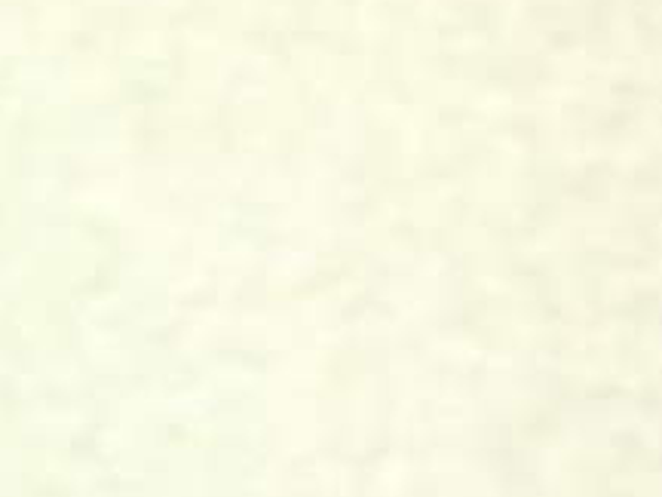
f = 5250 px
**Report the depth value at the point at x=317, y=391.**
50.1 cm.

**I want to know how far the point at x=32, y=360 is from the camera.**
50.3 cm.

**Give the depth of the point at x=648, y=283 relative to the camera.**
51.3 cm.

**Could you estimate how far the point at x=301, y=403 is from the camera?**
50.0 cm.

